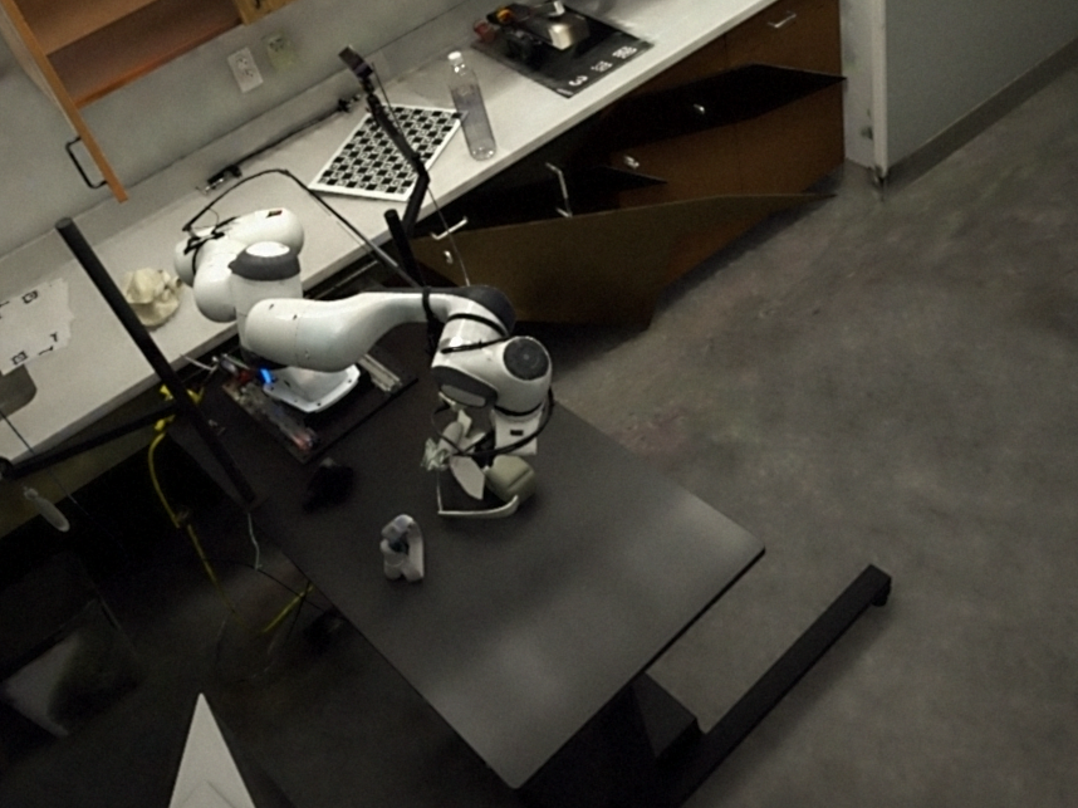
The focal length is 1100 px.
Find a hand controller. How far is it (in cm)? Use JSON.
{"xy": [395, 529], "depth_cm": 186.9}
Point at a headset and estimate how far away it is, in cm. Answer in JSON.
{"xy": [503, 475], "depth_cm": 197.2}
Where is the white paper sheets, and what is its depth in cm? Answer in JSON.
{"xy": [9, 321], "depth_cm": 280.1}
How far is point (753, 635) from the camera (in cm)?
264.7
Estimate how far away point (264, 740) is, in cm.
275.2
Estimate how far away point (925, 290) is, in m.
3.325
